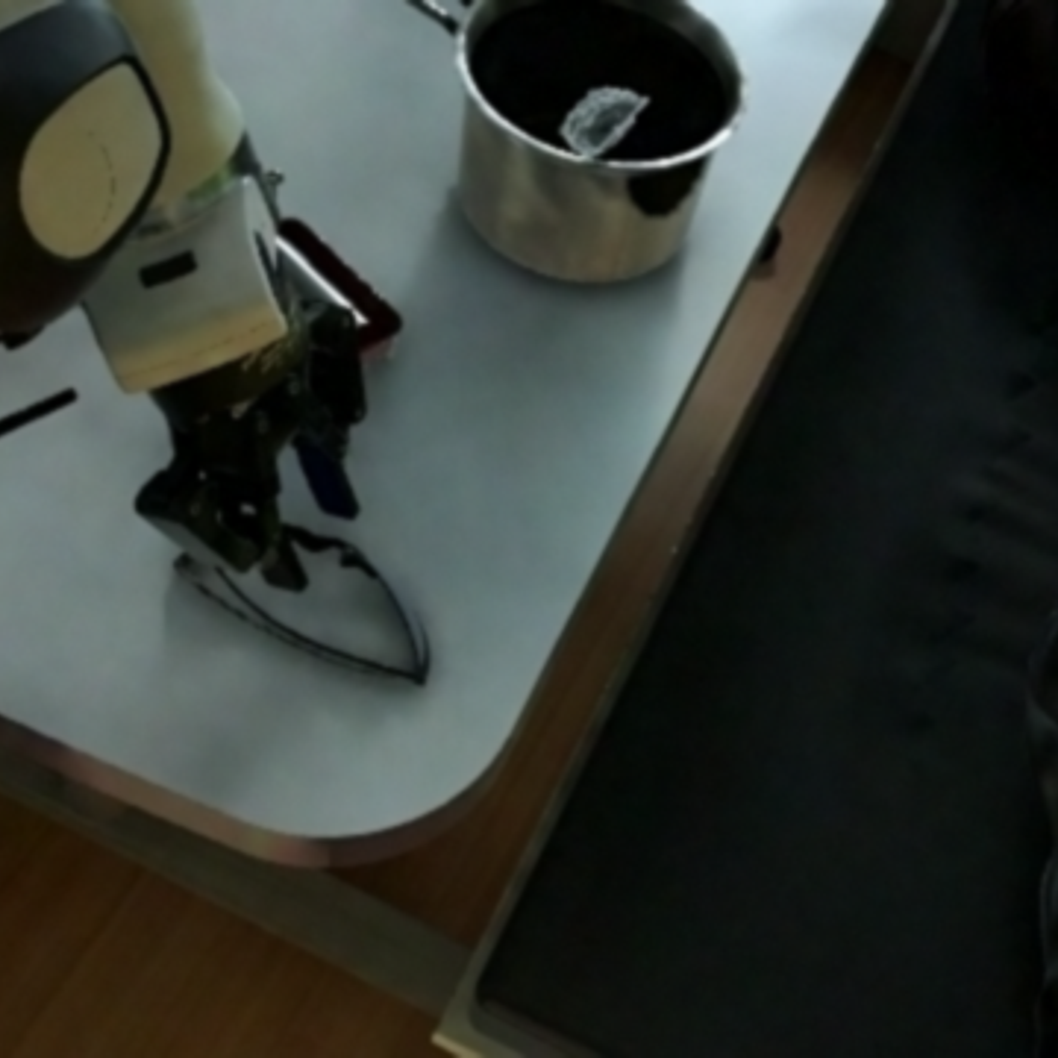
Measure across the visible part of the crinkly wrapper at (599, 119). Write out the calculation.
Physical size ≈ 4.1 cm
Edge pixels: (574, 149), (625, 91)
Size in the image = √((625 - 574)² + (149 - 91)²) = 77 px
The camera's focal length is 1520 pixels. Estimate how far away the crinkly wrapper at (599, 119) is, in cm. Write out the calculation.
Distance from the camera = focal length × physical size / size in the image = 1520 × 4.1 / 77 = 80.9 cm
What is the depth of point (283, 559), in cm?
70.1
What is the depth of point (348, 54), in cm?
99.0
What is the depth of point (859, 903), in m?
0.949
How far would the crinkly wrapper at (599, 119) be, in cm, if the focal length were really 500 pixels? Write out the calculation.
Distance from the camera = focal length × physical size / size in the image = 500 × 4.1 / 77 = 26.6 cm
